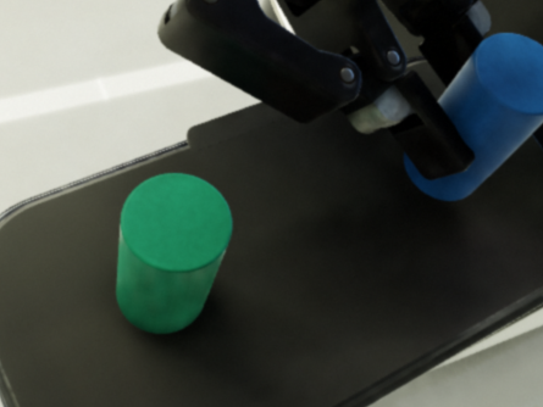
Prompt: whether pixel (162, 123) is farther from the viewer than the blue cylinder located at (487, 95)
Write 1 for yes and 0 for no.
Response: 1

Prompt: How far does the camera sit from the green cylinder located at (161, 290)? Roughly is fine.
Response: 8 inches

Prompt: From the green cylinder located at (161, 290), how far is the blue cylinder located at (487, 95)? Roughly is fine.
Response: 4 inches

Prompt: Which is nearer to the camera, would you say: pixel (437, 219) or pixel (408, 397)?
Response: pixel (437, 219)

